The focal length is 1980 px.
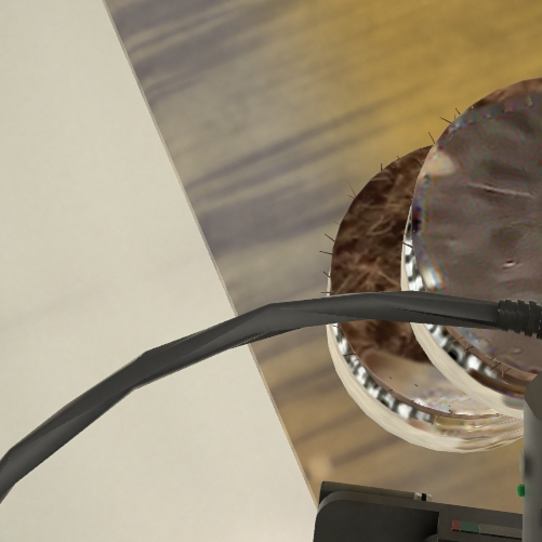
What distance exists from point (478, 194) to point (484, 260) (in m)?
0.02

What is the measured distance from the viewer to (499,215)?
538mm

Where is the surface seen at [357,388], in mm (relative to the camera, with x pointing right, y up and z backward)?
(27, -37, -627)

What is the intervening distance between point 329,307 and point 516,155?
163 mm

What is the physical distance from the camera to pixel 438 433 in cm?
61.6

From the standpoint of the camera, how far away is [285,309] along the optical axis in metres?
0.39

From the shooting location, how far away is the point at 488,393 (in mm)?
568

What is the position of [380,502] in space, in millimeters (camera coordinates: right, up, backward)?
(23, -48, -411)

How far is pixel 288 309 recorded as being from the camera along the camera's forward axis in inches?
15.49

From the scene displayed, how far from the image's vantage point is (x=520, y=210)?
53.8 cm

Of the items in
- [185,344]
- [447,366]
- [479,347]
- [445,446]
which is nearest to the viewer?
[185,344]

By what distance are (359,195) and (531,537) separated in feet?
1.04

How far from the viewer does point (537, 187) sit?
539 mm

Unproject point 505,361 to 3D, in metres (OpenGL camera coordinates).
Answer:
(0.063, -0.024, -0.530)

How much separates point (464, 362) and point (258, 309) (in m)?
0.18

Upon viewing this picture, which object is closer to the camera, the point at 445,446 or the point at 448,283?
the point at 448,283

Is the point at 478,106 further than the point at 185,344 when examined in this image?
Yes

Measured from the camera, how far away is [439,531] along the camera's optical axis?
39.9 cm

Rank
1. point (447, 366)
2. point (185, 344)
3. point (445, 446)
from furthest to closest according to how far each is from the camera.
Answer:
1. point (445, 446)
2. point (447, 366)
3. point (185, 344)

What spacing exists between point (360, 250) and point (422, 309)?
0.671 feet

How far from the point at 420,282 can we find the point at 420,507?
15.8cm

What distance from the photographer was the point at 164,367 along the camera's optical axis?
0.39 m

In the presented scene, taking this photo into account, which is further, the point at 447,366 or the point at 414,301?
the point at 447,366
